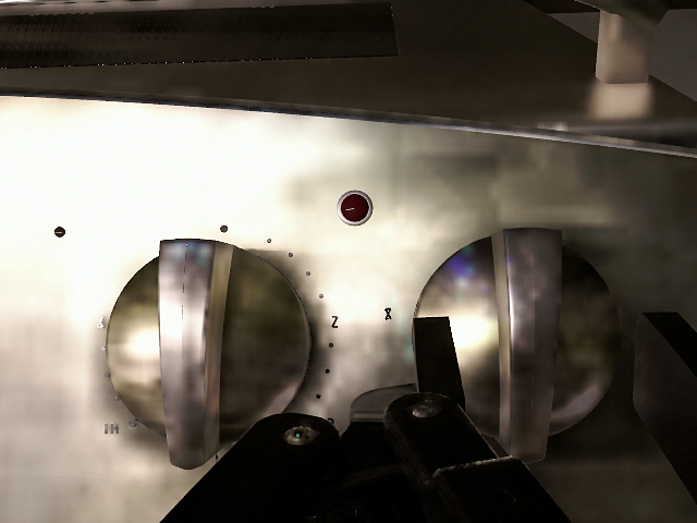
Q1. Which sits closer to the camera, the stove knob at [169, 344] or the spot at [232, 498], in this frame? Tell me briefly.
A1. Closer: the spot at [232, 498]

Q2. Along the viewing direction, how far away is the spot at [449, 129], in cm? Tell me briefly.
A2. The spot at [449, 129] sits about 21.9 centimeters away.

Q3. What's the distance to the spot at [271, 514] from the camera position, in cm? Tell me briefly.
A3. The camera is 10.2 centimeters from the spot at [271, 514].

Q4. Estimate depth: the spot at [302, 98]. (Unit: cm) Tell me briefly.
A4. It's about 33.2 centimeters away.

